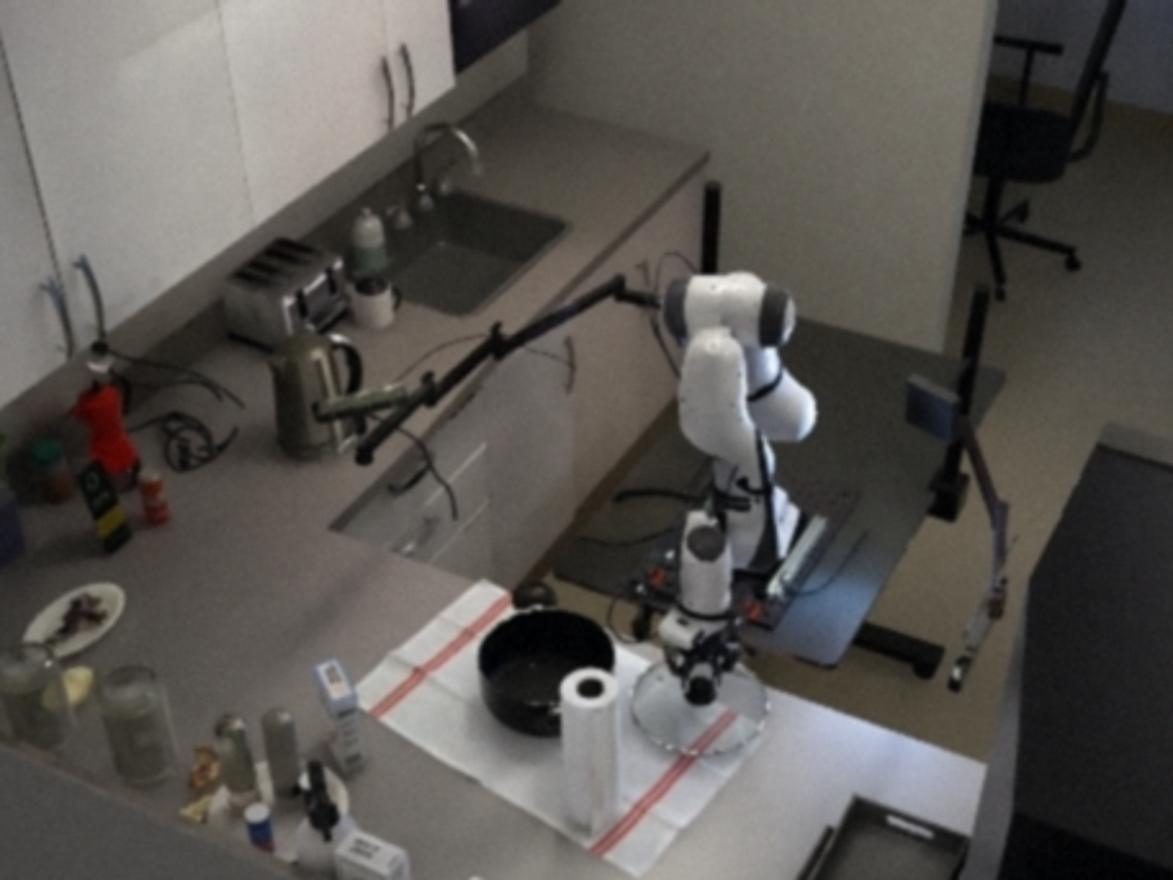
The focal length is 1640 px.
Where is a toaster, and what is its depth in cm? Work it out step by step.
Position in the image: (271, 297)
Edge pixels: (226, 310), (344, 271)
Size in the image = √((344 - 226)² + (310 - 271)²) = 124 px
True size ≈ 28.1 cm
Distance from the camera = focal length · true size / size in the image = 1640 · 28.1 / 124 = 371.6 cm
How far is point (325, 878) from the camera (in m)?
2.529
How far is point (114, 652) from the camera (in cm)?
302.8
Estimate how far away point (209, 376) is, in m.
3.711
